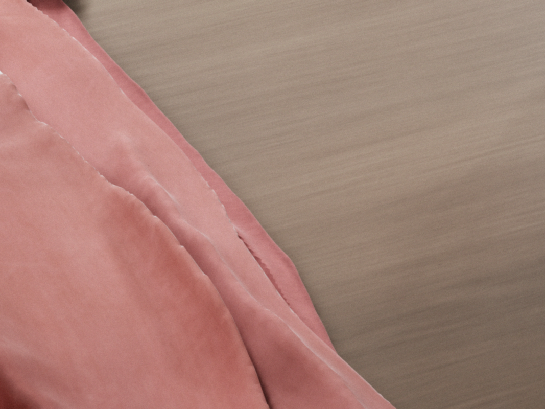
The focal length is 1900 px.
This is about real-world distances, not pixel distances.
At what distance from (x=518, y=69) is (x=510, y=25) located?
0.120 feet

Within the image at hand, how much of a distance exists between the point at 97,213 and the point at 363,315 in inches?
4.75

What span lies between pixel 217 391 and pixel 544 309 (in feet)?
0.560

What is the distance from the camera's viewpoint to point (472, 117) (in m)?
0.909

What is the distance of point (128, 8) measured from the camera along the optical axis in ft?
3.187

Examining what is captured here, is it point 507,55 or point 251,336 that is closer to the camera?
point 251,336

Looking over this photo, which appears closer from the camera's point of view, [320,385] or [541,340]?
[320,385]

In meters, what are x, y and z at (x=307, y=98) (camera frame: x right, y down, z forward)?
(0.017, -0.051, 0.918)

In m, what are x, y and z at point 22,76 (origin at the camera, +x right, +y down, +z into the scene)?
(-0.118, -0.060, 0.895)

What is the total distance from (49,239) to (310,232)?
128mm

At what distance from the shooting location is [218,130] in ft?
2.949

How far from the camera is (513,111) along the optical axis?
2.994ft

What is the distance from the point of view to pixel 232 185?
869 mm

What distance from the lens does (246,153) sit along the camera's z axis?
0.886 metres

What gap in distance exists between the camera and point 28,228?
30.80 inches

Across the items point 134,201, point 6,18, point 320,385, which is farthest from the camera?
point 6,18

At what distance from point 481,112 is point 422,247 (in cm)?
10.2

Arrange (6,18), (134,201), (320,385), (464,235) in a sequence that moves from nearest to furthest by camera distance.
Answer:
(320,385)
(134,201)
(464,235)
(6,18)

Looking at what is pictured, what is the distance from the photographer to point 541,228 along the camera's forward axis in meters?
0.850

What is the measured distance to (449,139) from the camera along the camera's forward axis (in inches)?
35.27

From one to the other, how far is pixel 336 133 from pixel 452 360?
154 millimetres

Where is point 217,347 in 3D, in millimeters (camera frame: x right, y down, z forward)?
(-21, 55, 724)

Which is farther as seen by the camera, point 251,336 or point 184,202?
point 184,202
